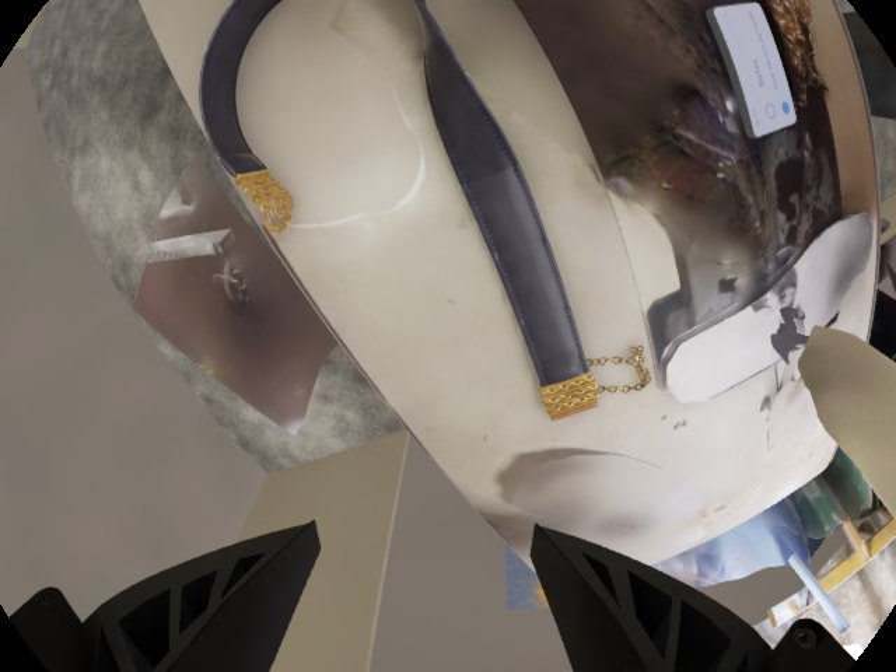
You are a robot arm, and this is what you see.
Expressed in the hand's own frame, the displacement to the white insole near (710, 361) is 20 cm to the right, 1 cm up and 14 cm forward.
Expressed in the hand's own frame, the displacement to the dark navy strap near (464, 143) is 1 cm to the right, 13 cm up and 10 cm forward.
Expressed in the hand's own frame, the displacement to the mobile phone is 19 cm to the right, 18 cm up and 7 cm forward.
Expressed in the hand's own frame, the displacement to point (571, 352) is 8 cm to the right, 2 cm up and 14 cm forward.
Expressed in the hand's own frame, the displacement to point (238, 14) is 10 cm to the left, 21 cm up and 6 cm forward.
